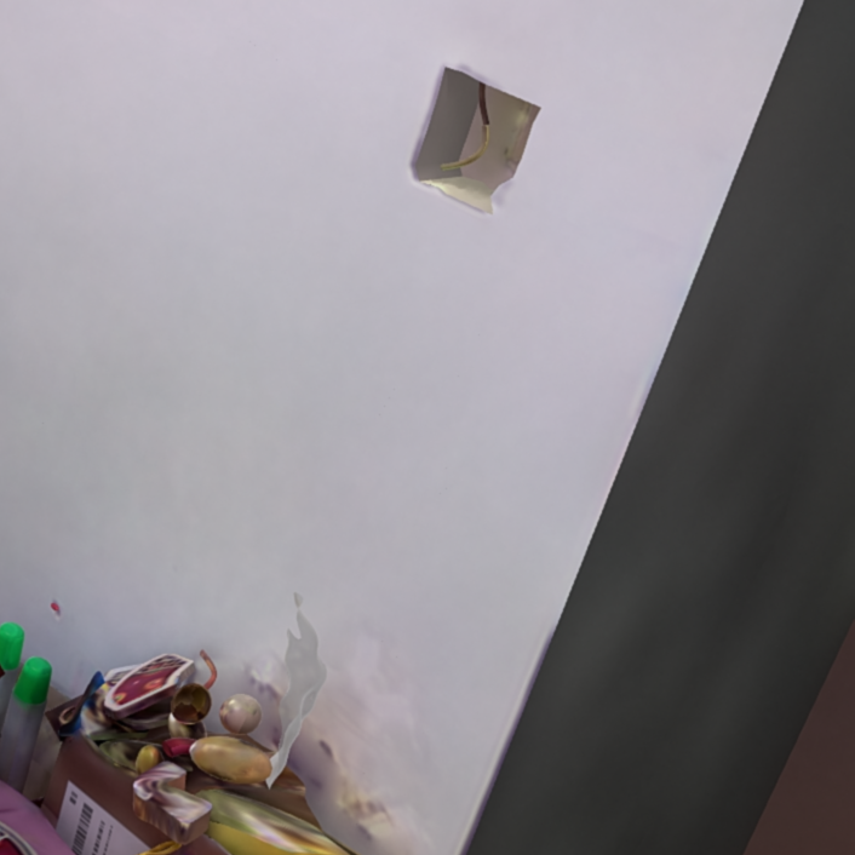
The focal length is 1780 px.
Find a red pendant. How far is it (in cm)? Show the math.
Pixel: (131, 699)
Endpoints: (104, 706), (193, 661)
Size in the image = √((193 − 104)² + (706 − 661)²) = 100 px
Physical size ≈ 7.3 cm
Distance = focal length × physical size / size in the image = 1780 × 7.3 / 100 = 129.9 cm
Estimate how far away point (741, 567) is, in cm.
146.8
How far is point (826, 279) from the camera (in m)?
1.277
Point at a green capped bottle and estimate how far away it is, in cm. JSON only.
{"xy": [21, 715], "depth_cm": 132.1}
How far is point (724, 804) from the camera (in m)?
1.874
